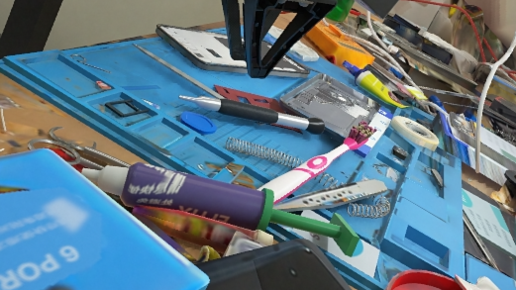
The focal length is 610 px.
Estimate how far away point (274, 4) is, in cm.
41.5
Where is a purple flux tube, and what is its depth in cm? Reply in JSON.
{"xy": [182, 195], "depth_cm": 30.0}
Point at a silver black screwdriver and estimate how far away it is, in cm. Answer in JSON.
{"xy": [296, 122], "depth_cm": 48.3}
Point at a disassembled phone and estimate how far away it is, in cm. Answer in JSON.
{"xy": [212, 50], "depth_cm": 57.0}
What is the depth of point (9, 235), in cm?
19.1
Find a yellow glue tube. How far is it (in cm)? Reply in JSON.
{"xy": [366, 81], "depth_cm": 73.4}
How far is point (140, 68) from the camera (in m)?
0.468
